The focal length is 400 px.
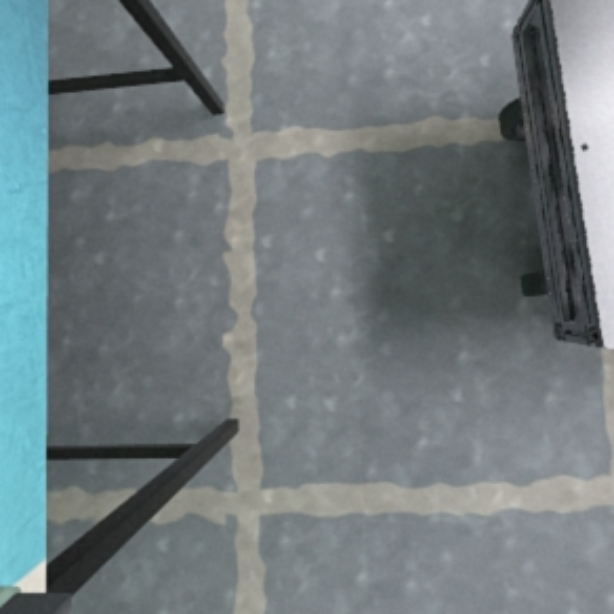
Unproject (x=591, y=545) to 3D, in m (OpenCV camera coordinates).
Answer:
(0.598, 0.472, 0.821)

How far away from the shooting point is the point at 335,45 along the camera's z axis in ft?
2.90

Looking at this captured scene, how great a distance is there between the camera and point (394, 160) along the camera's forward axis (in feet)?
2.84

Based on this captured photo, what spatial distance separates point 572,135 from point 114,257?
95.1cm

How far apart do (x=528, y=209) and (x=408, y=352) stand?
417mm

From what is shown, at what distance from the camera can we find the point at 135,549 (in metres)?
0.99

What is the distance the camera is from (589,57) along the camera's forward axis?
464 mm

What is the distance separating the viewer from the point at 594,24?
461mm

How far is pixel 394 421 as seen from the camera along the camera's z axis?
883 mm

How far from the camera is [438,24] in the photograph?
83.9 centimetres

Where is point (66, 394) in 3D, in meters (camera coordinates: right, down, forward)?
(-0.527, 0.176, 1.008)

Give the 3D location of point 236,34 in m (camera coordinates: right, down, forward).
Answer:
(-0.157, -0.682, 0.923)

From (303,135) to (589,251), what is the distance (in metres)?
0.66

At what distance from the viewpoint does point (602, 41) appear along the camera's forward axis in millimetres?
460

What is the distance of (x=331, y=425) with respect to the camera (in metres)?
0.91
